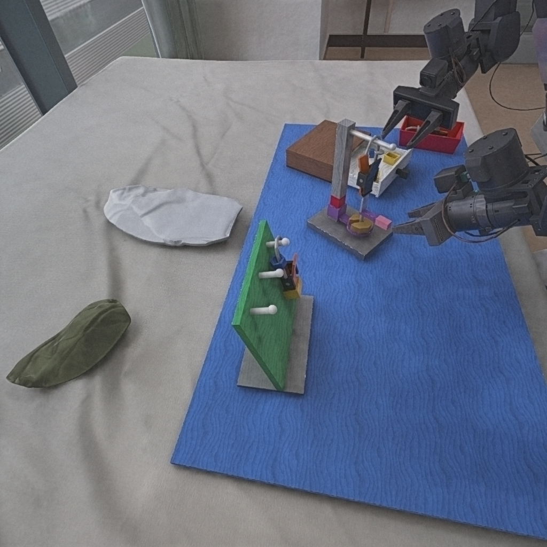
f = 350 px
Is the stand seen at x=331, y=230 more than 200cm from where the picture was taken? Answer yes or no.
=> no
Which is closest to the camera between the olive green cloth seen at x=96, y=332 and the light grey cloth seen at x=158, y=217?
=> The olive green cloth, I think.
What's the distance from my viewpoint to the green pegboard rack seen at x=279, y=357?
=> The depth is 50.9cm.
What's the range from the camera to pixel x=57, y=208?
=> The depth is 88.6cm.
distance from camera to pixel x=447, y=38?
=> Close to 58.8cm.
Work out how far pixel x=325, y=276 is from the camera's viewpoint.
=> Estimated at 66.6cm.
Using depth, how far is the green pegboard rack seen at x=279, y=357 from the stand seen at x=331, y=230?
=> roughly 32.1cm
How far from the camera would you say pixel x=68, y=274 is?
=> Close to 71.1cm.
